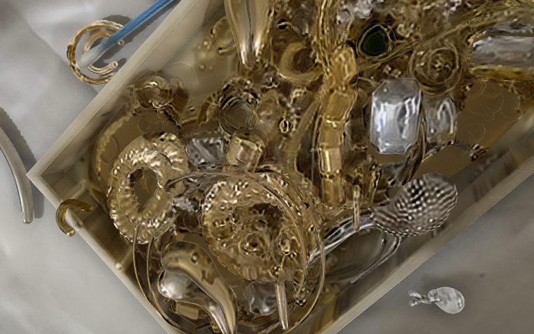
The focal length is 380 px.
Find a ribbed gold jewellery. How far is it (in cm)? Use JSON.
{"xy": [120, 182], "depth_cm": 15.1}
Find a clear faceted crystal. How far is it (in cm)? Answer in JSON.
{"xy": [389, 131], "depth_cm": 12.8}
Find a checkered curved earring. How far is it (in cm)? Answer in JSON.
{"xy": [406, 208], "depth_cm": 12.6}
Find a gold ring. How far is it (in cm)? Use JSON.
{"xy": [74, 69], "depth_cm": 15.7}
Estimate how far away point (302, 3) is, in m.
0.139
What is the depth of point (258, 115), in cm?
14.1
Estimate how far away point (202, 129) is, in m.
0.149
